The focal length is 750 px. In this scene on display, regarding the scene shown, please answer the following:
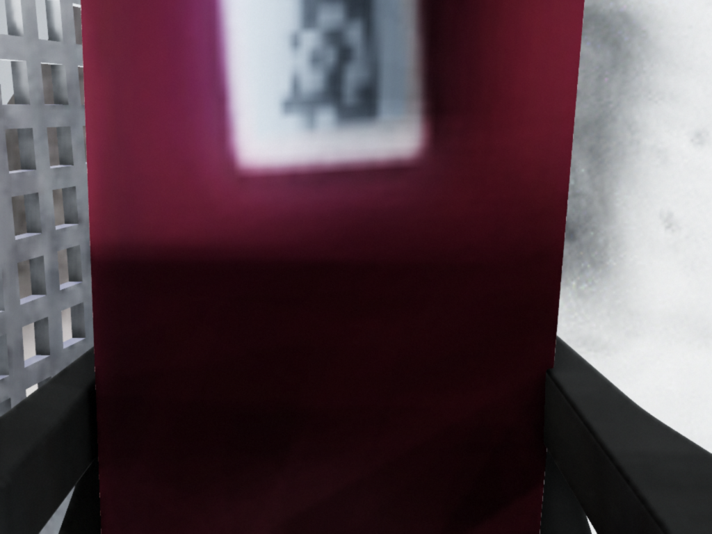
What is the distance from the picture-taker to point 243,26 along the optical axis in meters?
0.08

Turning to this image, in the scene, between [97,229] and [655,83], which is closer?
[97,229]

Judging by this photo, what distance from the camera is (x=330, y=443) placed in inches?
3.53

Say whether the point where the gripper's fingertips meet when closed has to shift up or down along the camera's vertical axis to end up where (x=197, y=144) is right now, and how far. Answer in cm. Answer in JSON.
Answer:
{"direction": "up", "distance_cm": 2.6}

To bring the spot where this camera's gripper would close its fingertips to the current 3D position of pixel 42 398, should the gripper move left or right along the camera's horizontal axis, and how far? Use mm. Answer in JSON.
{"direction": "left", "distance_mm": 31}

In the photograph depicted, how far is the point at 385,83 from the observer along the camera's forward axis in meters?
0.08

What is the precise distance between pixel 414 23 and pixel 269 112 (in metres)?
0.02

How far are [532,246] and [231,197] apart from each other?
3.4cm

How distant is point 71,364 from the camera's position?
0.10 m

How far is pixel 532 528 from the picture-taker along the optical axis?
0.09m

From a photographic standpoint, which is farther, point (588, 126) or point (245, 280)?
point (588, 126)

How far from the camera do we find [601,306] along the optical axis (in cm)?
18.0

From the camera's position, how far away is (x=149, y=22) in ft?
0.26

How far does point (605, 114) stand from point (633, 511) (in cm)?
12.5

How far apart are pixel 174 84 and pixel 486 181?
3.6 centimetres

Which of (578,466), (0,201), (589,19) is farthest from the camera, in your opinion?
(589,19)

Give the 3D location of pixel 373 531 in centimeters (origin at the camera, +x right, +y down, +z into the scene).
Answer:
(0.2, 3.3, 9.2)

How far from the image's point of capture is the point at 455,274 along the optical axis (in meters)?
0.09

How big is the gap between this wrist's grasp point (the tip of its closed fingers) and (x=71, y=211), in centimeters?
6.7

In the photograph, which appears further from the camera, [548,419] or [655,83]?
[655,83]

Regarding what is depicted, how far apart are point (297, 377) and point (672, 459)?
4.1cm

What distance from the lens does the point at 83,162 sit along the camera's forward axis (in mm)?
151

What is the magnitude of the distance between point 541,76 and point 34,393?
68 millimetres

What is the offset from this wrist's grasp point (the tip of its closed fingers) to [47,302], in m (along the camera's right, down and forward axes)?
(-0.054, -0.006, 0.028)

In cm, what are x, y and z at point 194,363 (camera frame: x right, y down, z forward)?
(-1.9, 1.1, 8.7)

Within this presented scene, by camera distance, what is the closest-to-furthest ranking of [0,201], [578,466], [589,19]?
[578,466] → [0,201] → [589,19]

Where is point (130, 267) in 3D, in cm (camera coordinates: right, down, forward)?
(-2.6, 0.0, 8.5)
